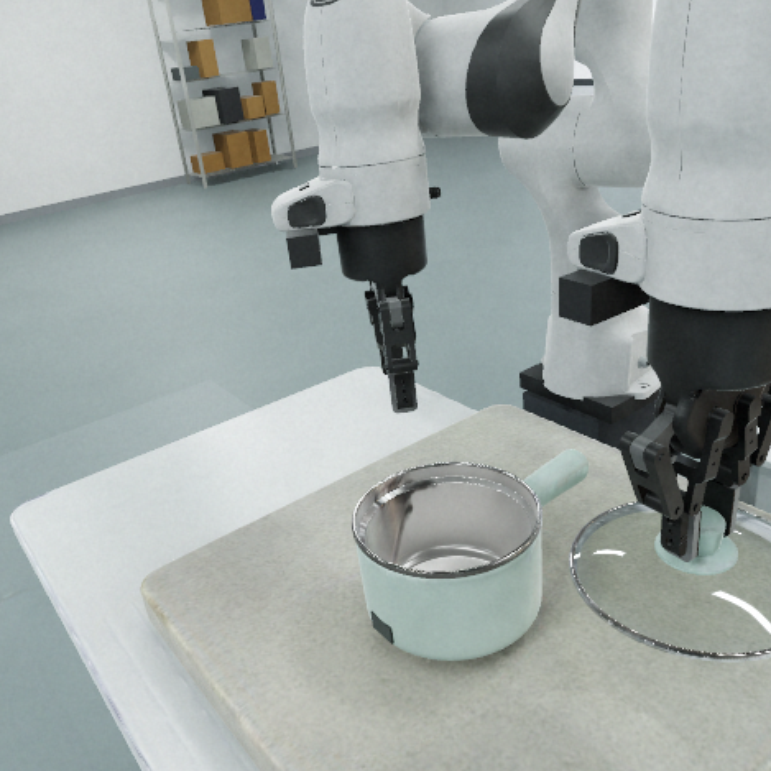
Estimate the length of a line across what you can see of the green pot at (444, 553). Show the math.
True size: about 17.4 cm
Edge pixels: (466, 462), (486, 655)
Apparent size = sqrt((486 - 466)^2 + (655 - 462)^2) = 194 px
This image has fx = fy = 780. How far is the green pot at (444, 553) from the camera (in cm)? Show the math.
Distance = focal length * true size / apparent size = 780 * 17.4 / 194 = 70.0 cm
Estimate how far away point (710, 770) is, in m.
0.522
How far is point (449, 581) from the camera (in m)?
0.582
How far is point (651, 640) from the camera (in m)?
0.456
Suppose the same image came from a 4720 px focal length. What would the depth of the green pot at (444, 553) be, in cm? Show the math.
Distance = focal length * true size / apparent size = 4720 * 17.4 / 194 = 423.3 cm
